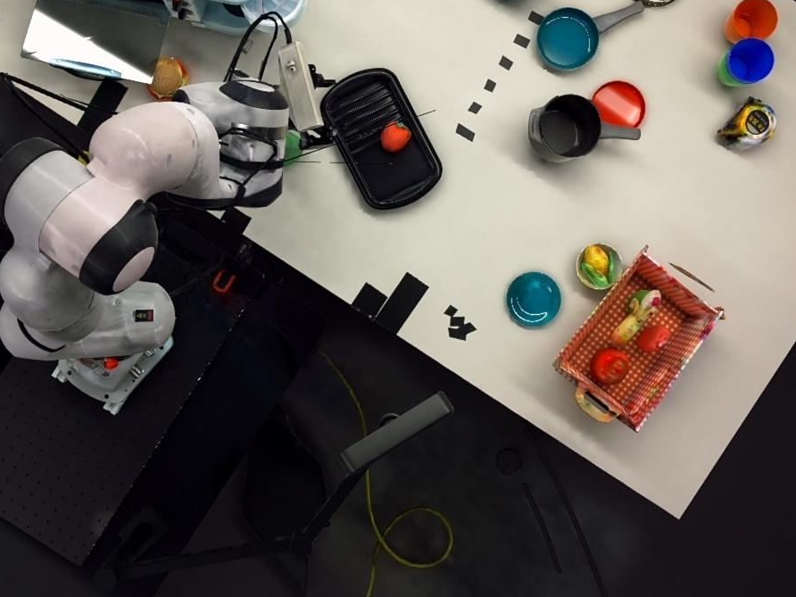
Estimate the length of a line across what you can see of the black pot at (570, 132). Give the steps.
True span ≈ 10.8 cm
Opposite edges: (572, 93), (590, 152)
Span in the image = √((590 - 572)² + (152 - 93)²) = 62 px
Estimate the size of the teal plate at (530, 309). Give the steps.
True span ≈ 9.9 cm
Opposite edges: (534, 272), (534, 326)
Span in the image = 326 - 272 = 54 px
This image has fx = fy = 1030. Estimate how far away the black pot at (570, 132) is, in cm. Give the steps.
Depth = focal length × true span / span in the image = 1030 × 10.8 / 62 = 179.4 cm
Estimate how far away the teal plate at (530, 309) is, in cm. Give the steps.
Depth = focal length × true span / span in the image = 1030 × 9.9 / 54 = 188.8 cm
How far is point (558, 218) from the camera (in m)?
1.88
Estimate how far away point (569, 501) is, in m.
2.62
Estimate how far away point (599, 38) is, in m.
1.86
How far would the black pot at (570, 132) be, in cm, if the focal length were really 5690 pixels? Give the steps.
Depth = focal length × true span / span in the image = 5690 × 10.8 / 62 = 991.2 cm
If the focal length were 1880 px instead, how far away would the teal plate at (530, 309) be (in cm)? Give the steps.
Depth = focal length × true span / span in the image = 1880 × 9.9 / 54 = 344.7 cm
